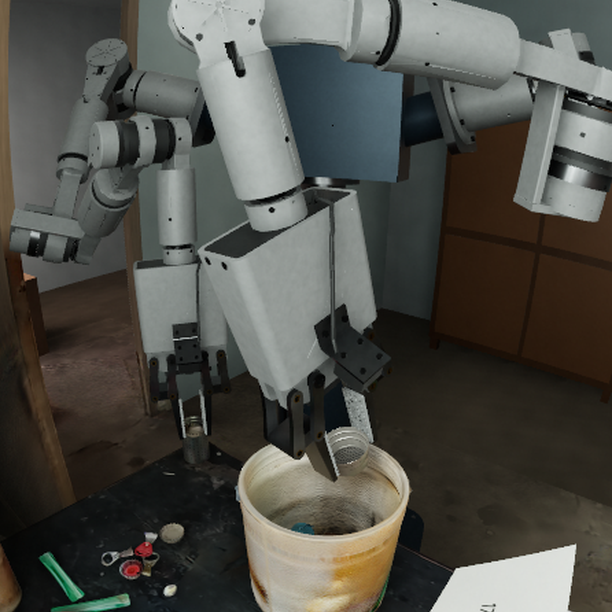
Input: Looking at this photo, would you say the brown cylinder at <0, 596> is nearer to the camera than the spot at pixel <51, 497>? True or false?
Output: true
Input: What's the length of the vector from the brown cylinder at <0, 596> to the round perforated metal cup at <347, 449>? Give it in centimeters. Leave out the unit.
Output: 36.5
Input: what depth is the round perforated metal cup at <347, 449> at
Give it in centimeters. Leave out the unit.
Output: 40.9
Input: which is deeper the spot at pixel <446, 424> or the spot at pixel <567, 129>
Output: spot at pixel <446, 424>
